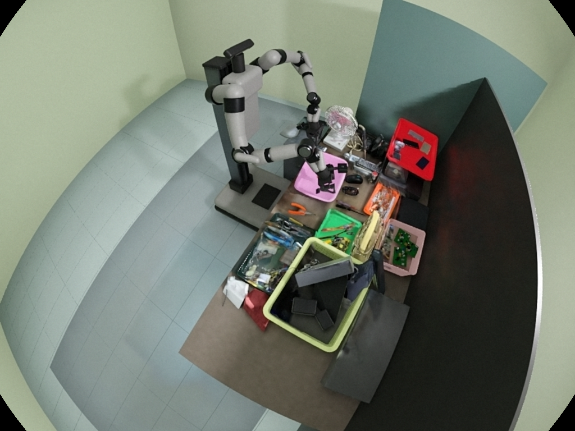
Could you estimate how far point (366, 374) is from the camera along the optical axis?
689 millimetres

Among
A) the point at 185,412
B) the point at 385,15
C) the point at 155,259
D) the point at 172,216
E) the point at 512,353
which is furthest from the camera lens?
the point at 172,216

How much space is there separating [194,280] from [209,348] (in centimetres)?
90.8

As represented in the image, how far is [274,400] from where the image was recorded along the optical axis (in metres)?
0.706

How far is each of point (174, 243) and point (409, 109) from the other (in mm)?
1963

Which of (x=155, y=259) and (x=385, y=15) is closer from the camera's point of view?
(x=385, y=15)

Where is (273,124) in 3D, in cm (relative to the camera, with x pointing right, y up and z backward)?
(-16.2, 103.0, -249.6)

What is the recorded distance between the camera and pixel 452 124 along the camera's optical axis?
3.500ft

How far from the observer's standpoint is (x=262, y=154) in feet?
3.060

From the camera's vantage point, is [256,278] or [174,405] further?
[174,405]

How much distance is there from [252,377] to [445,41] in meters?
1.749

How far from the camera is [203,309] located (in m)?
1.520

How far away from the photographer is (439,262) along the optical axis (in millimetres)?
751

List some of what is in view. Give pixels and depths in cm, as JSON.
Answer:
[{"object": "blue handled pliers", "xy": [291, 238], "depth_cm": 102.5}, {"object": "light green basket", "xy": [341, 333], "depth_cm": 77.1}, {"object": "green plastic tray", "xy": [333, 217], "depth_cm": 111.1}, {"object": "red tray", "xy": [402, 128], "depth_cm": 123.4}]

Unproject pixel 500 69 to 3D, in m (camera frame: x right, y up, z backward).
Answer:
(1.063, 0.729, -0.644)

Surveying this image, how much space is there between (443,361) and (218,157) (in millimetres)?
2317

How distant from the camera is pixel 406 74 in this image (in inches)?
39.52

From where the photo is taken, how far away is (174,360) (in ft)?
4.304
